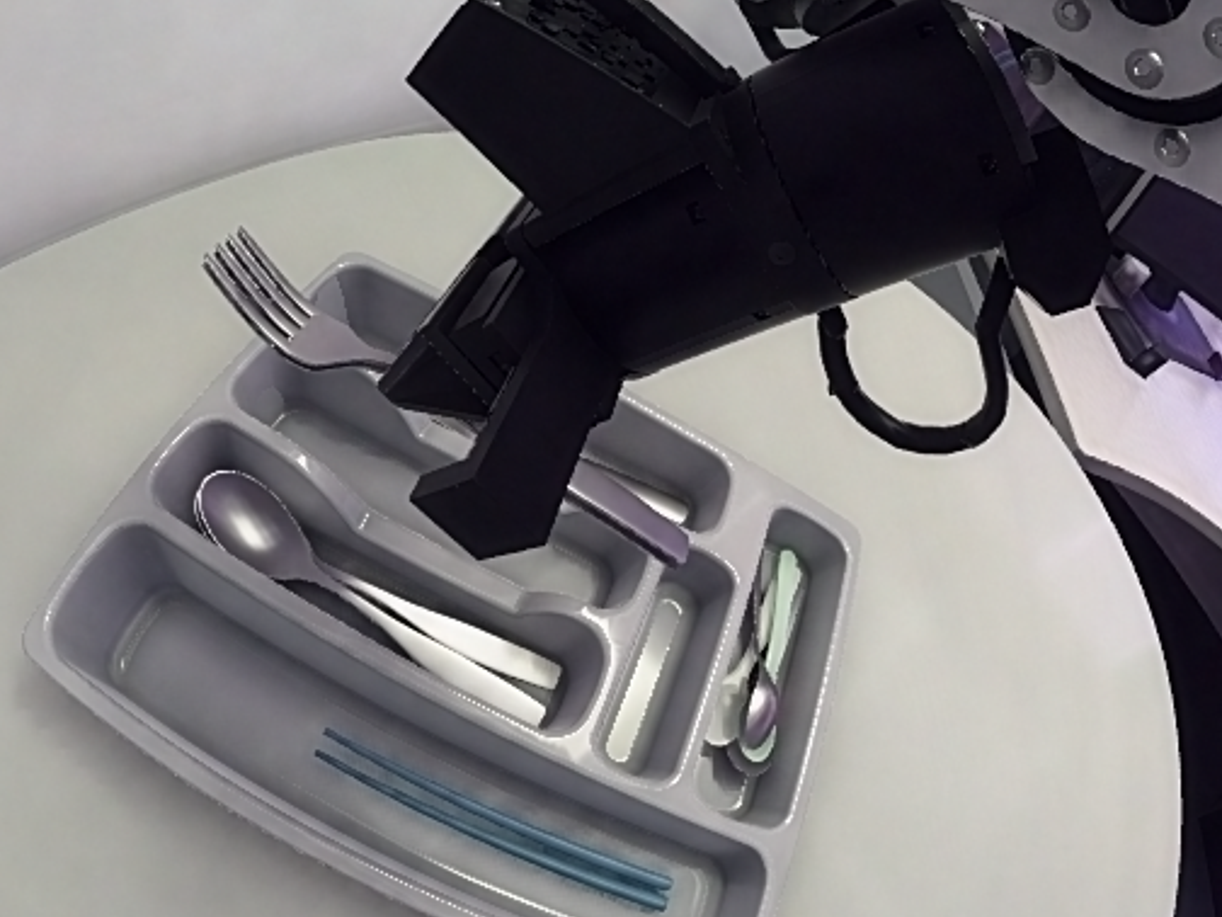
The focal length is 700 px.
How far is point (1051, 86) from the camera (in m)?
0.08
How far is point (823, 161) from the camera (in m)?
0.12
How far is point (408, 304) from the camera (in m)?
0.39
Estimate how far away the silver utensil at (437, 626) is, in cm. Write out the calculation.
Physical size: about 12.8 cm
Edges: (325, 574), (557, 682)
Size in pixels = sqrt((557 - 325)^2 + (682 - 574)^2) = 256 px
Depth = focal length * physical size / size in pixels = 700 * 12.8 / 256 = 35.0 cm
